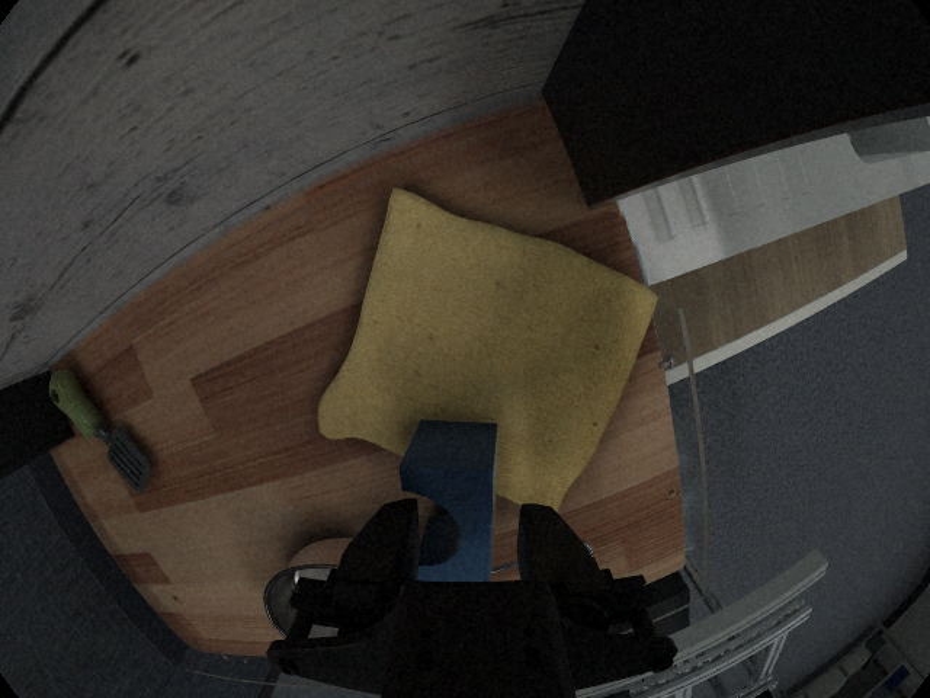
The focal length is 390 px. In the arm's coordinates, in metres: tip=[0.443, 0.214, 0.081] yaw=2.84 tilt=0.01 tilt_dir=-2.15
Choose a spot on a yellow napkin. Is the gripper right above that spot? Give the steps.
Yellow napkin: at (515, 294)
Spot straight below the gripper: (467, 500)
Gap right in the picture ≈ 0.017 m
Gap up in the picture ≈ 0.077 m
Picture right, in the arm's axes = (cos(yaw), sin(yaw)) = (cos(2.84), sin(2.84)) = (-0.955, 0.297)
Picture up, in the arm's axes = (-sin(yaw), cos(yaw)) = (-0.297, -0.955)
Move = gap right · picture right + gap up · picture up = 0.017 · (-0.955, 0.297) + 0.077 · (-0.297, -0.955) = (-0.039, -0.068) m
Target = tip + move = (0.443, 0.214) + (-0.039, -0.068) = (0.404, 0.146) m
Distance to move = √((-0.039)² + (-0.068)²) = 0.078 m
Lined up (within 0.02 m)? 0.078 ≥ 0.02, so no
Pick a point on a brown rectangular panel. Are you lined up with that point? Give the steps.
Brown rectangular panel: at (786, 323)
Spot straight below the gripper: (467, 500)
Gap right in the picture ≈ 0.288 m
Gap up in the picture ≈ 0.052 m
Picture right, in the arm's axes = (cos(yaw), sin(yaw)) = (cos(2.84), sin(2.84)) = (-0.955, 0.297)
Picture up, in the arm's axes = (-sin(yaw), cos(yaw)) = (-0.297, -0.955)
Move = gap right · picture right + gap up · picture up = 0.288 · (-0.955, 0.297) + 0.052 · (-0.297, -0.955) = (-0.290, 0.036) m
Target = tip + move = (0.443, 0.214) + (-0.290, 0.036) = (0.153, 0.250) m
Distance to move = √((-0.290)² + 0.036²) = 0.292 m
Lined up (within 0.02 m)? 0.292 ≥ 0.02, so no
